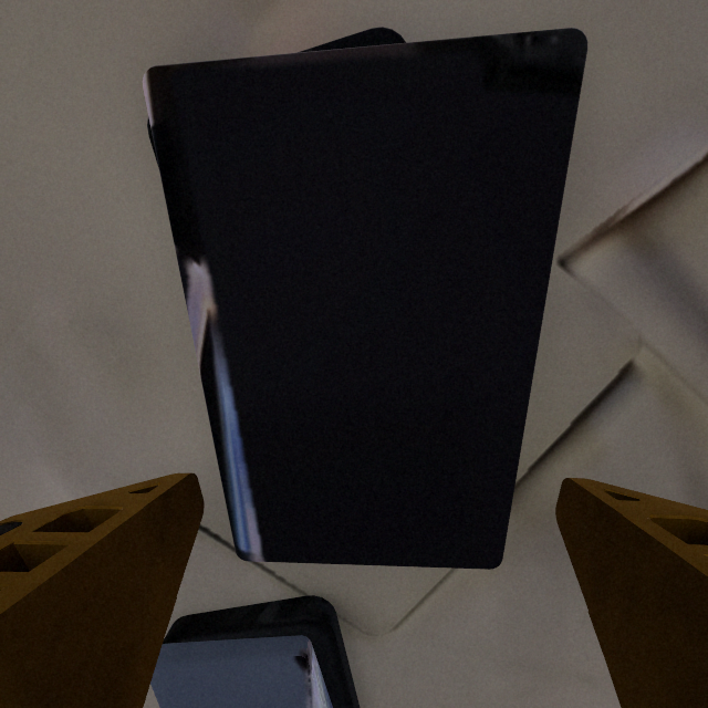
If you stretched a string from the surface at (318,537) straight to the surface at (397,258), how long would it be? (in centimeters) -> 8.2 cm.
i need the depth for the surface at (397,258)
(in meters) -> 0.082 m.
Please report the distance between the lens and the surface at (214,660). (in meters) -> 0.124 m.
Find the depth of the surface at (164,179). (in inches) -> 3.2 in.
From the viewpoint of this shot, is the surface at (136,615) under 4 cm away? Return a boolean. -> False
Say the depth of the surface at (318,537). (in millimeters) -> 101 mm.
